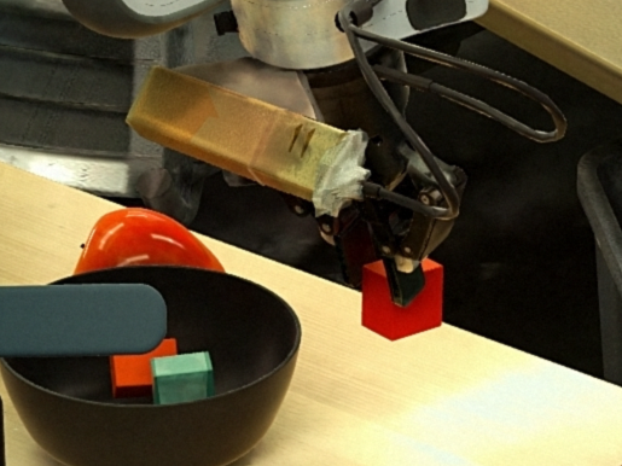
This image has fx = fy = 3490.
Measured in 3D, the distance from the surface at (361,114) to the surface at (100,203) is 48 cm.
Looking through the camera, the surface at (81,432) is about 188 cm away.
Along the camera's viewing axis, the surface at (57,448) is 190 cm out.
The photo places the surface at (100,203) at a depth of 224 cm.
Along the camera's viewing axis, the surface at (361,114) is 180 cm out.
The z-distance from the camera to the surface at (519,426) is 197 cm.
The surface at (350,321) appears at a camera distance of 209 cm.
